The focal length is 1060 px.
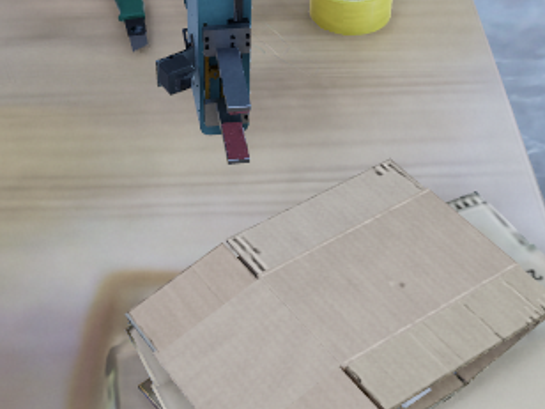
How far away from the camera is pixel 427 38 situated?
1165 mm

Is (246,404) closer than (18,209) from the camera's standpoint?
Yes

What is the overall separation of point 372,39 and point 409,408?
548 millimetres

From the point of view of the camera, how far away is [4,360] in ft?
2.766

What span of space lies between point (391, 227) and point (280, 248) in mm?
87

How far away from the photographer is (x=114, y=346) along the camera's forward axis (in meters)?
0.854

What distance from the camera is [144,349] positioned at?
78.6 cm

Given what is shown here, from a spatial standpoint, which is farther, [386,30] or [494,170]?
[386,30]

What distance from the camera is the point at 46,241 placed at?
36.94 inches

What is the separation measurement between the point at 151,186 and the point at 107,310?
153 mm

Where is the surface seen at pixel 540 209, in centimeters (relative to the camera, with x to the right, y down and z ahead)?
(24.5, 0.5, 96.9)

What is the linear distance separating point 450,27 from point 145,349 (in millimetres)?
576

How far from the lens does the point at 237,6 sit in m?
0.831

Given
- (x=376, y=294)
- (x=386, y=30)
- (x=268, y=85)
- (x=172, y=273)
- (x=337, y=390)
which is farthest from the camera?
(x=386, y=30)

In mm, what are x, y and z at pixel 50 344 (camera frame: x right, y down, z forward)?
(-178, 112, 855)

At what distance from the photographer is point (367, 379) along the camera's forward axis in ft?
2.309

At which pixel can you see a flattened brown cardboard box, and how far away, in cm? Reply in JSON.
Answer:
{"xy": [289, 385], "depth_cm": 71.4}

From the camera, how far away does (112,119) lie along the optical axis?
1.061 meters
